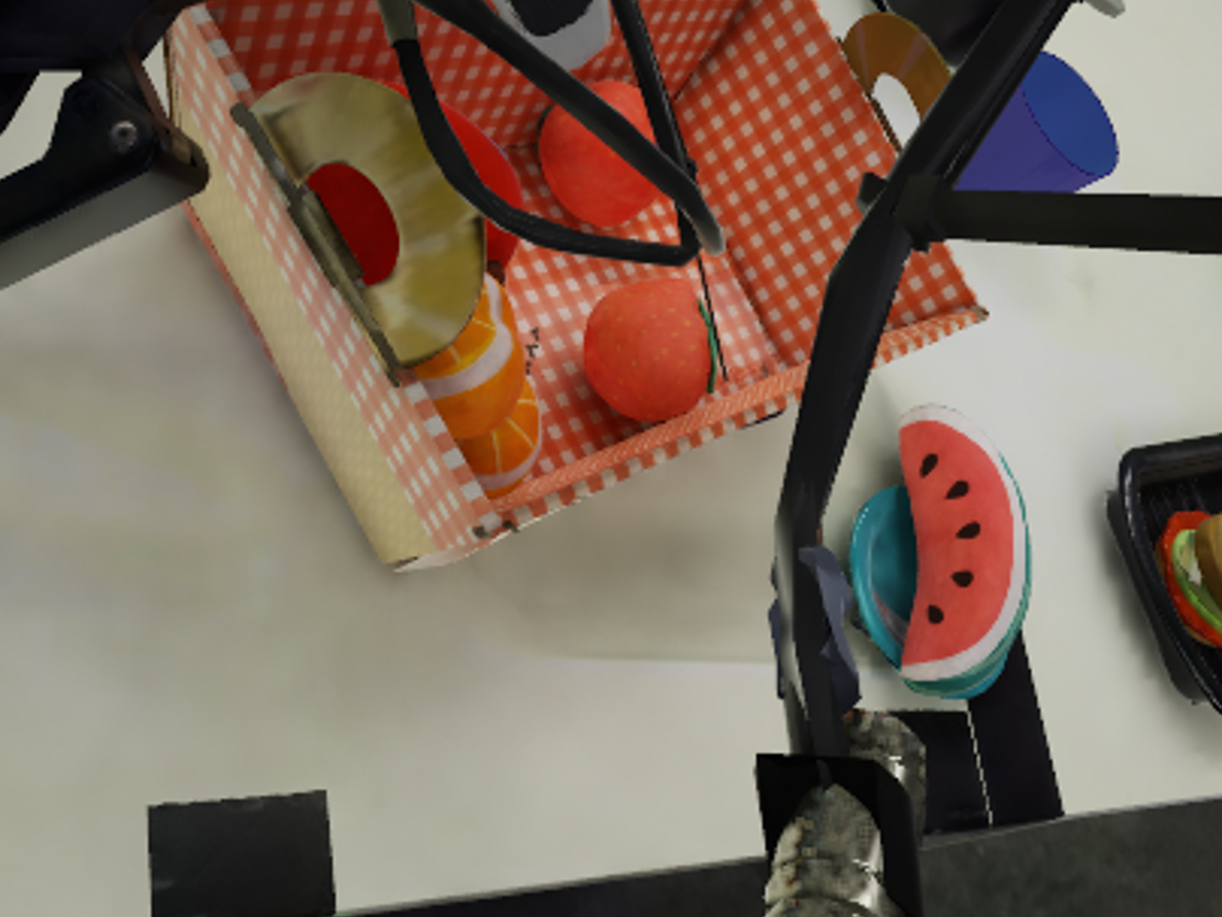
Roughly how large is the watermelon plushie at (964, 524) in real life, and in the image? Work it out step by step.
Real size ≈ 12.5 cm
Opposite edges: (963, 414), (967, 689)
Size in pixels = √((967 − 963)² + (689 − 414)²) = 275 px
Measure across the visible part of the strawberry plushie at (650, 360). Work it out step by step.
Real size ≈ 5.2 cm
Opposite edges: (650, 279), (650, 419)
Size in pixels = 419 − 279 = 140 px
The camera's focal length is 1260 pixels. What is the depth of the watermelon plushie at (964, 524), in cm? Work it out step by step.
Depth = focal length × real size ÷ size in pixels = 1260 × 12.5 ÷ 275 = 57.3 cm
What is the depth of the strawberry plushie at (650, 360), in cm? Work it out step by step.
Depth = focal length × real size ÷ size in pixels = 1260 × 5.2 ÷ 140 = 46.8 cm
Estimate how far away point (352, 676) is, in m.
0.395
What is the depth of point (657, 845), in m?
0.438
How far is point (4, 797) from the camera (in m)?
0.326
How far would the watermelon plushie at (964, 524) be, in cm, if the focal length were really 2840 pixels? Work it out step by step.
Depth = focal length × real size ÷ size in pixels = 2840 × 12.5 ÷ 275 = 129.1 cm
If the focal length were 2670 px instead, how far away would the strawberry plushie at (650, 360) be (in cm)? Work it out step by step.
Depth = focal length × real size ÷ size in pixels = 2670 × 5.2 ÷ 140 = 99.2 cm
